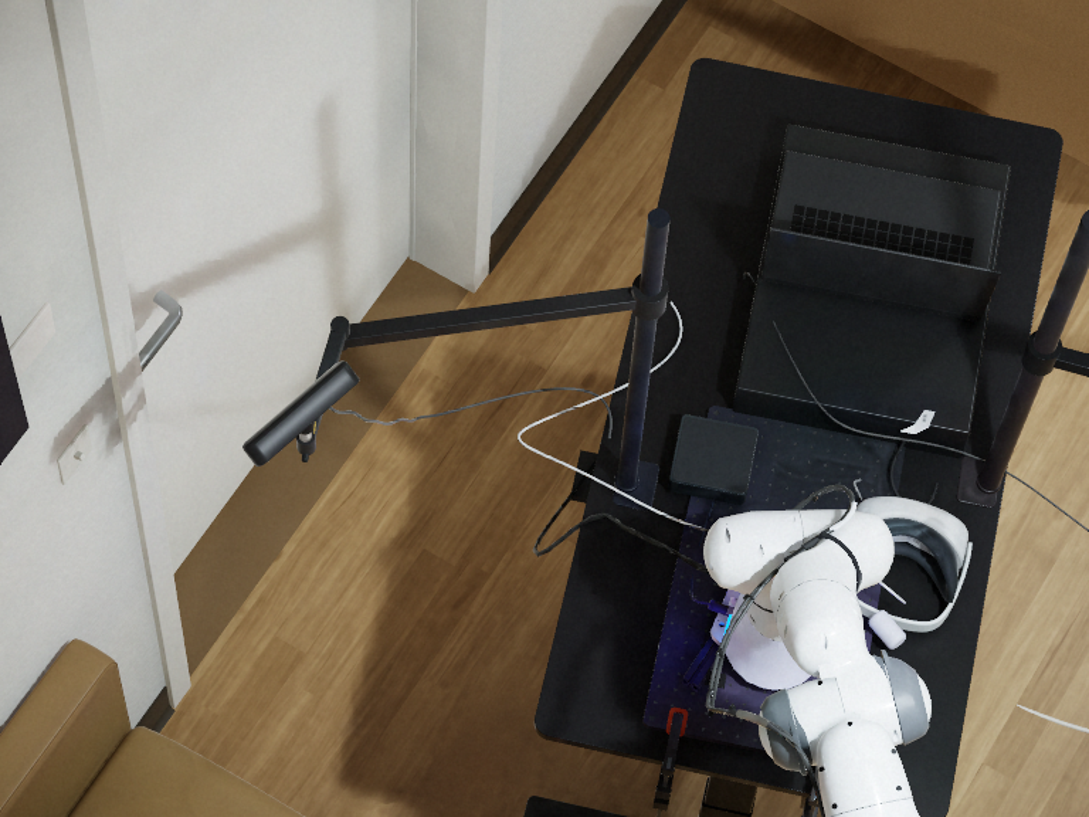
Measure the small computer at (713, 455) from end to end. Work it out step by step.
True span: about 12.1 cm
Edge pixels: (705, 498), (721, 421)
Span in the image = sqrt((721 - 705)^2 + (498 - 421)^2) = 79 px
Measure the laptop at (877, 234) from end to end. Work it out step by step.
True span: about 33.9 cm
Edge pixels: (772, 215), (990, 256)
Span in the image = sqrt((990 - 772)^2 + (256 - 215)^2) = 222 px
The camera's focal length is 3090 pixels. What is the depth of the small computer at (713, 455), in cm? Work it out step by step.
Depth = focal length * true span / span in the image = 3090 * 12.1 / 79 = 473.3 cm
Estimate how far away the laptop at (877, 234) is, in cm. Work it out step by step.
Depth = focal length * true span / span in the image = 3090 * 33.9 / 222 = 471.9 cm
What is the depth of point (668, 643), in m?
4.52
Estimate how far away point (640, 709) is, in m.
4.49
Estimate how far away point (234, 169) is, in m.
4.59
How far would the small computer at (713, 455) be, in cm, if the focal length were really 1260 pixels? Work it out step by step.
Depth = focal length * true span / span in the image = 1260 * 12.1 / 79 = 193.0 cm
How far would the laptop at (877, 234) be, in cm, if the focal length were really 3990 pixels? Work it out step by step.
Depth = focal length * true span / span in the image = 3990 * 33.9 / 222 = 609.3 cm
